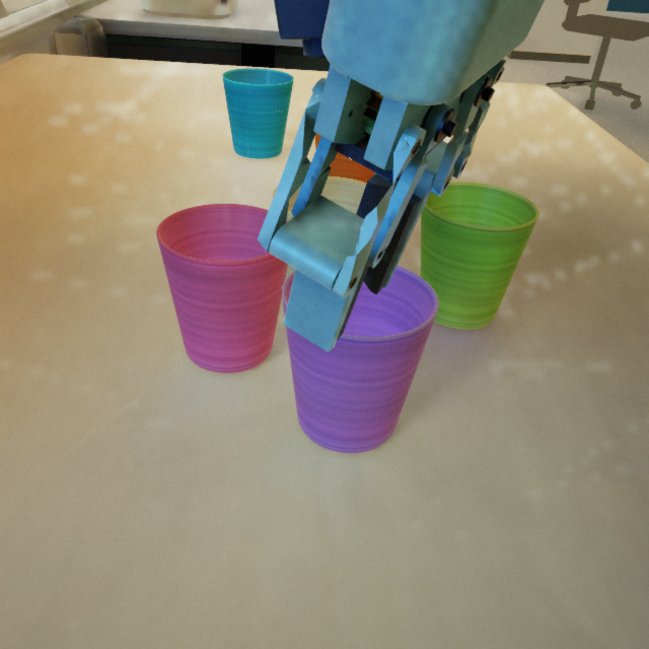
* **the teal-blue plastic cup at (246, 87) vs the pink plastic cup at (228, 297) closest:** The pink plastic cup
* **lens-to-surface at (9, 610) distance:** 24.9 centimeters
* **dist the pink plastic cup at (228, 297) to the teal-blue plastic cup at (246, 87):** 38.7 centimeters
